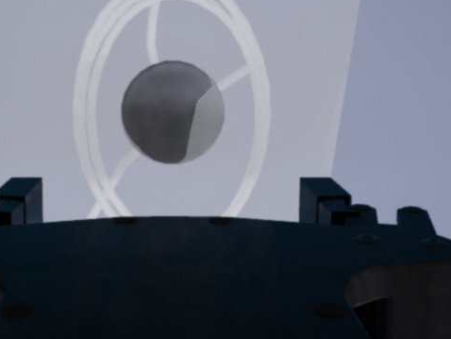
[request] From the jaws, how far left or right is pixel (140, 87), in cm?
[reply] left: 0.8 cm
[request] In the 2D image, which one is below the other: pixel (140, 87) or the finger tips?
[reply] the finger tips
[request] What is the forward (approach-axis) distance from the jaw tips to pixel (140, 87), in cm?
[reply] 3.2 cm
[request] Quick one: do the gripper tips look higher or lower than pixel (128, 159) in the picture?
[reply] lower
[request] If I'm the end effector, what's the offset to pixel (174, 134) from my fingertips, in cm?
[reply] right: 0.1 cm, up: 1.5 cm, forward: 3.3 cm
